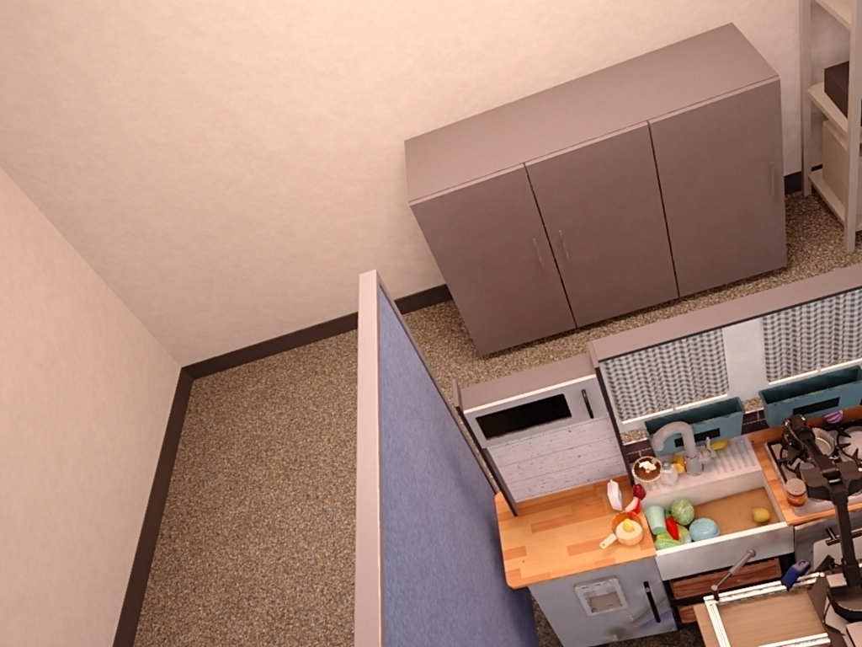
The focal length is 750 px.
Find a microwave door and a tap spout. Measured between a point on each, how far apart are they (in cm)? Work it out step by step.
Microwave door: pixel (561, 407), depth ≈ 178.0 cm
Tap spout: pixel (689, 438), depth ≈ 189.1 cm
Difference across the image ≈ 35.6 cm
Depth difference = 189.1 - 178.0 = 11.1 cm
Total distance = √(difference across the image² + depth difference²) = √(35.6² + 11.1²) = 37.3 cm
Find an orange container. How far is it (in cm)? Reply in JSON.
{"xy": [634, 537], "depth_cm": 193.4}
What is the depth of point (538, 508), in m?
2.091
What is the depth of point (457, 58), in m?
2.803
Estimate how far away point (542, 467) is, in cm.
201.9
